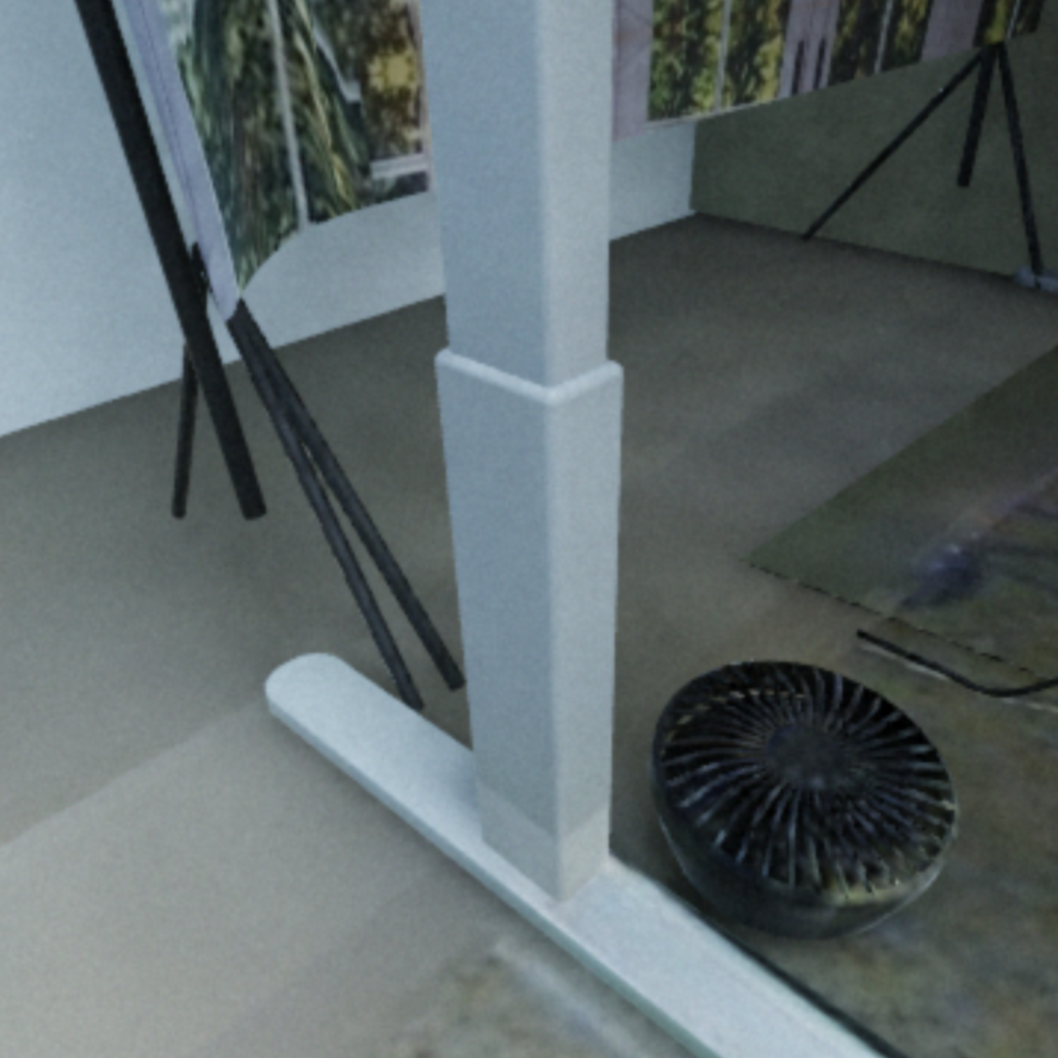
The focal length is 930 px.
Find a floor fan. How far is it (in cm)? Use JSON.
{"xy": [766, 817], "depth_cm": 63.3}
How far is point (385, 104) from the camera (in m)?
0.714
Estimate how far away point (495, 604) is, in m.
0.496
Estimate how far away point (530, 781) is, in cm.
55.8
